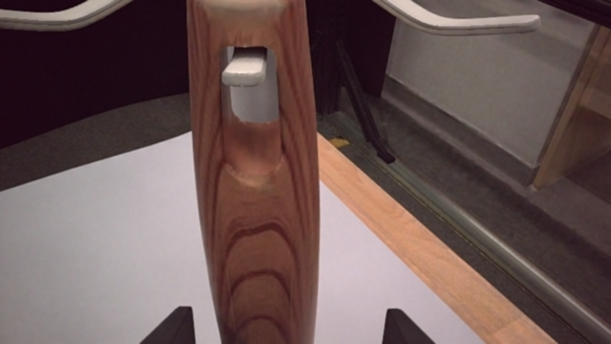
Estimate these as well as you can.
With pixel 275,161 set to zero depth, pixel 100,177 sits at 0.585 m.
The estimated depth of the kitchen utensil @ 273,195 from the camera is 0.082 m.
Comparing how far pixel 577,320 and pixel 296,140 are from the camera, the farther is pixel 577,320.
By my estimate, pixel 24,93 is 1.617 m from the camera.
The estimated depth of pixel 1,8 from the camera is 1.450 m.
Along the camera's viewing axis, pixel 379,81 is 1.950 m out.
Straight-line distance, pixel 100,177 to the kitchen utensil @ 273,195: 0.644 m.
As the crow flies, pixel 275,161 to pixel 379,81 is 1.926 m.
